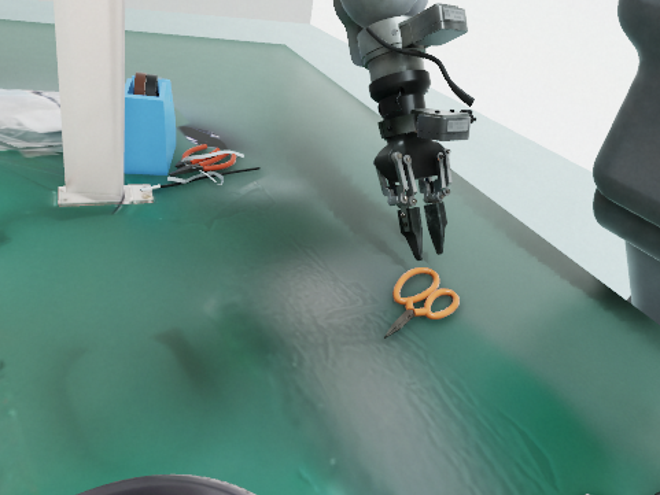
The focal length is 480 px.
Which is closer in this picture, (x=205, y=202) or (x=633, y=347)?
(x=633, y=347)

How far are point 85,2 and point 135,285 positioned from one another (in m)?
0.268

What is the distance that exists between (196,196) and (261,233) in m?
0.110

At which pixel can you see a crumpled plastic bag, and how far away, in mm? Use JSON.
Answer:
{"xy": [22, 124], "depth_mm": 674}

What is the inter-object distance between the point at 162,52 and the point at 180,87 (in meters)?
0.260

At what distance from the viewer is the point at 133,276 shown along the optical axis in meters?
0.467

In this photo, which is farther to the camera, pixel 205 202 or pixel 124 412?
pixel 205 202

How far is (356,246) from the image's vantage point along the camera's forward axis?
575 millimetres

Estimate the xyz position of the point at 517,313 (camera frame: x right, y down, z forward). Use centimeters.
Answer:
(20.7, 7.2, 51.2)

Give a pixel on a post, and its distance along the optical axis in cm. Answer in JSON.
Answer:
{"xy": [89, 3], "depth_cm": 45.9}

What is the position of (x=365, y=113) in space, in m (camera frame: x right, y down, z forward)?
(0.080, -0.295, 1.037)

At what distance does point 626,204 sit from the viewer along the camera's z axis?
1.633 ft

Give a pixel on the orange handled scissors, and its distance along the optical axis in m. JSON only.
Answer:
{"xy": [431, 291], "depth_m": 0.511}

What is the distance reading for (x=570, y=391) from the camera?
425 millimetres

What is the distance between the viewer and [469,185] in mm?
793

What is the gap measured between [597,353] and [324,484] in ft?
1.063

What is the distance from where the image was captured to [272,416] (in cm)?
35.9

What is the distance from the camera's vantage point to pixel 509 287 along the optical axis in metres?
0.553

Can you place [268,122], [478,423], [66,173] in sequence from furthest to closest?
[268,122] > [66,173] > [478,423]

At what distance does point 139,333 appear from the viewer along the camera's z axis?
40.8cm
